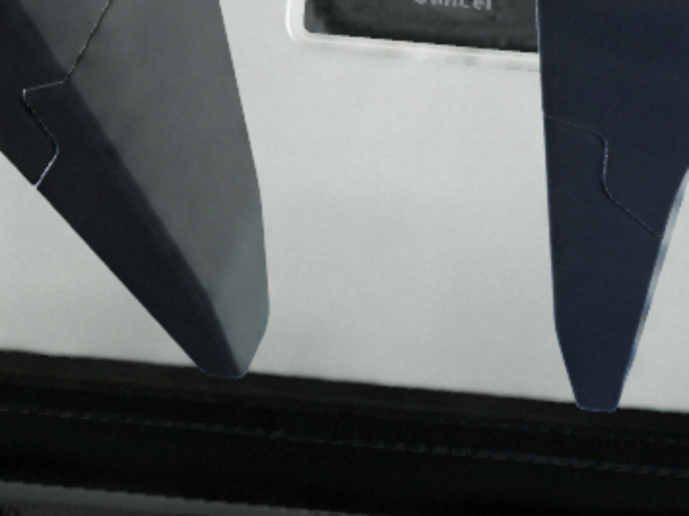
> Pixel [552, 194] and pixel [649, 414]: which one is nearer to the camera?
pixel [552, 194]
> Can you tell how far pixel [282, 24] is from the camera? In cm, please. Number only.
78.2
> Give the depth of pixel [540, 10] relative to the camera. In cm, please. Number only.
36.0
